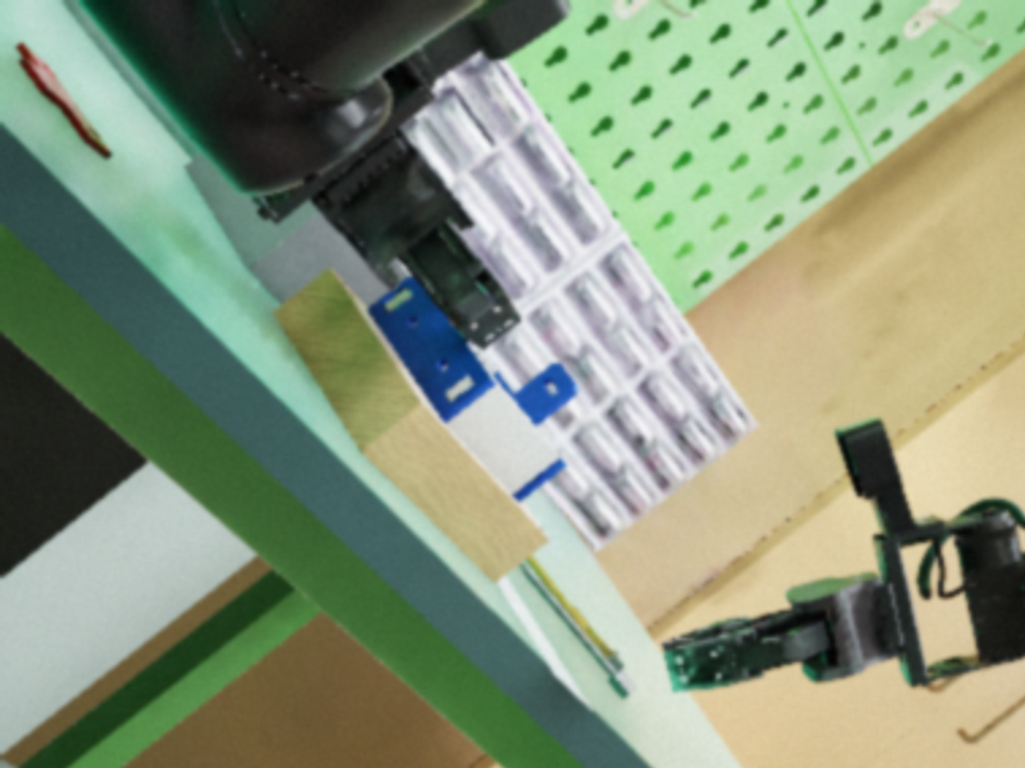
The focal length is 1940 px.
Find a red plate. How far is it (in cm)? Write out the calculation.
Position in the image: (42, 74)
Edges: (17, 43), (102, 157)
Span in the image = √((102 - 17)² + (157 - 43)²) = 142 px
True span ≈ 6.4 cm
Distance from the camera = focal length · true span / span in the image = 1940 · 6.4 / 142 = 87.4 cm
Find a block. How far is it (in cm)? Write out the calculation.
Position in the image: (307, 318)
Edges: (295, 294), (515, 567)
Span in the image = √((515 - 295)² + (567 - 294)²) = 351 px
True span ≈ 19.2 cm
Distance from the camera = focal length · true span / span in the image = 1940 · 19.2 / 351 = 106.1 cm
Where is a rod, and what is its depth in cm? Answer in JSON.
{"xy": [587, 641], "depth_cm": 127.6}
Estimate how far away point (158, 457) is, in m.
1.011
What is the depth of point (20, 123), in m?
0.767
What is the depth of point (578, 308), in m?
1.865
